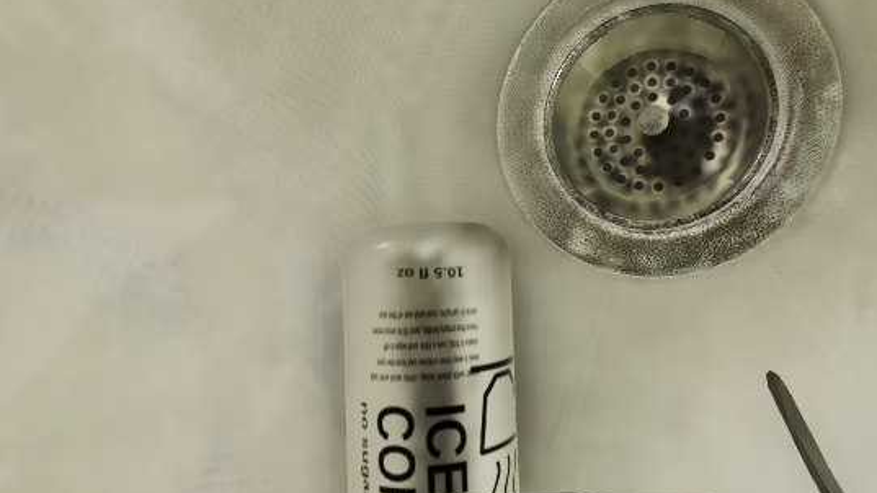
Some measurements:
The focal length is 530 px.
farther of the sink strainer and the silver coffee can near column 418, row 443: the sink strainer
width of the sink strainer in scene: 8.0 cm
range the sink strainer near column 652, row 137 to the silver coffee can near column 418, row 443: 14.1 cm
